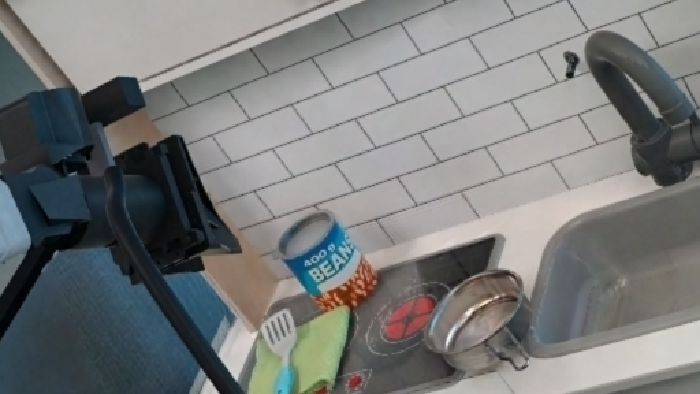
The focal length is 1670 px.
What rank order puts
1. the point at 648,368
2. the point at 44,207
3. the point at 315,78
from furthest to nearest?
1. the point at 315,78
2. the point at 648,368
3. the point at 44,207

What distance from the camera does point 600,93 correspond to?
1462 mm

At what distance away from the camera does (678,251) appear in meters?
1.47

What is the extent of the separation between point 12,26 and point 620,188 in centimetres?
56.5

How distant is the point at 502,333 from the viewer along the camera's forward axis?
1378 mm

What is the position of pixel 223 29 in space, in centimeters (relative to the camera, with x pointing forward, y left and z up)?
(144.8, 11.0, 14.5)

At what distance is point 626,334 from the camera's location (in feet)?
4.34

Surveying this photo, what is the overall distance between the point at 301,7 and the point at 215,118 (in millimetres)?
229

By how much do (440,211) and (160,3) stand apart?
34.6cm

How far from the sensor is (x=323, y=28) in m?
1.50

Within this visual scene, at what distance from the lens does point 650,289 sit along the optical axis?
1.48 m

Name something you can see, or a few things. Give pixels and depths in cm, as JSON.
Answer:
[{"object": "spatula", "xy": [280, 382], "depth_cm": 152.0}, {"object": "silver metal pot", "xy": [483, 320], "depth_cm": 144.8}, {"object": "tin can", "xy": [327, 267], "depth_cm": 156.5}]

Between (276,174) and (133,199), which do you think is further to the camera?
(276,174)

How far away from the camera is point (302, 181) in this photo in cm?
162.6

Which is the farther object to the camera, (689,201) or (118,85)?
(689,201)

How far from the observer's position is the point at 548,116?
4.900 ft

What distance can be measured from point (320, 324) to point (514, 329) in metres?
0.26

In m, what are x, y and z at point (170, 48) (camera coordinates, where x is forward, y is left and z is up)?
(1.479, 0.159, 0.131)
